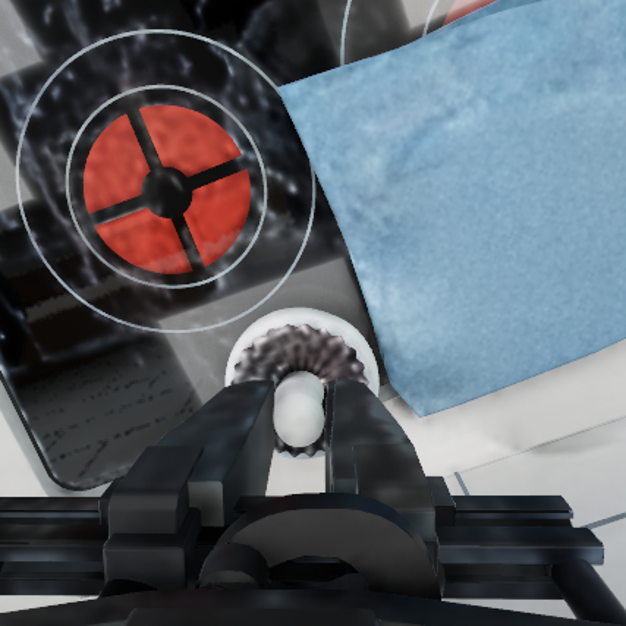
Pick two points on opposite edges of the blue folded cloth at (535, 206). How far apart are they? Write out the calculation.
Real size ≈ 10.8 cm
Endpoints: (463, 17), (592, 353)
Size in the image = √((592 − 463)² + (353 − 17)²) = 360 px
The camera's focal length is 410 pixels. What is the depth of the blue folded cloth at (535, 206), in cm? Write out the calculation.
Distance = focal length × real size / size in the image = 410 × 10.8 / 360 = 12.3 cm
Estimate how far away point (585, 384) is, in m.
0.14
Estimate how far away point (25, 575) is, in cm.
6.3
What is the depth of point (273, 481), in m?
0.15
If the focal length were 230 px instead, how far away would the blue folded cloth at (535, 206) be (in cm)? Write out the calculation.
Distance = focal length × real size / size in the image = 230 × 10.8 / 360 = 6.9 cm
